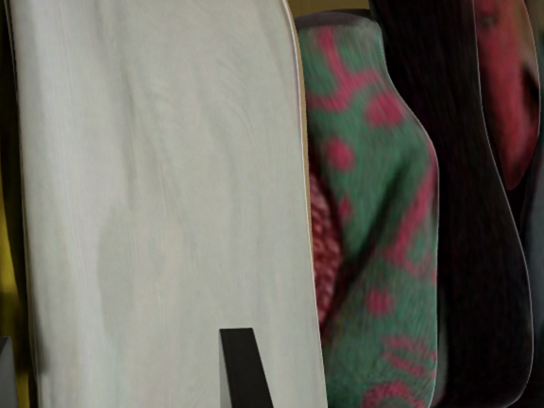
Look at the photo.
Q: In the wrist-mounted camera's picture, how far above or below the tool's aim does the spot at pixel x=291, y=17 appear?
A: 54mm up
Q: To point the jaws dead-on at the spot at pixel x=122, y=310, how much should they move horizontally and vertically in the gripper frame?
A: 5mm left / 22mm down
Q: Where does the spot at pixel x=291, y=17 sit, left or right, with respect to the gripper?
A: right
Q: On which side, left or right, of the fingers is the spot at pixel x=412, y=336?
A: right
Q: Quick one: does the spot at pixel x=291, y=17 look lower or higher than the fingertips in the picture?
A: higher
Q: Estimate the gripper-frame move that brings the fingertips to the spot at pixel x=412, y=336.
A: 174mm right / 161mm down / 356mm forward
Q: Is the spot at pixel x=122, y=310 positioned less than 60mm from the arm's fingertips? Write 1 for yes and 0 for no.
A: 0
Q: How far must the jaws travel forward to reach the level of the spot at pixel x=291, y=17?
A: 312mm
